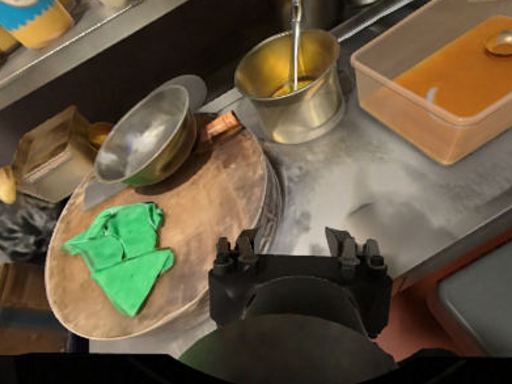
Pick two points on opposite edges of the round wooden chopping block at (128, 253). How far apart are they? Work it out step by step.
Real size ≈ 41.0 cm
Edges: (44, 278), (281, 208)
Size in pixels = √((281 - 44)² + (278 - 208)²) = 247 px
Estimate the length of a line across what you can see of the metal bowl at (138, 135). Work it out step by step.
Real size ≈ 16.6 cm
Edges: (108, 184), (188, 104)
Size in pixels = √((188 - 108)² + (184 - 104)²) = 113 px
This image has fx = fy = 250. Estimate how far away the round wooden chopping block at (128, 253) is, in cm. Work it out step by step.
Distance from the camera = focal length · real size / size in pixels = 250 · 41.0 / 247 = 41.5 cm
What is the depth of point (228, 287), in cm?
11.4
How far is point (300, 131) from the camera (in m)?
0.47
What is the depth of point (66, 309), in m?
0.37
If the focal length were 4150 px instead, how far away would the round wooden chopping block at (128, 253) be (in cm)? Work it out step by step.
Distance from the camera = focal length · real size / size in pixels = 4150 · 41.0 / 247 = 688.9 cm
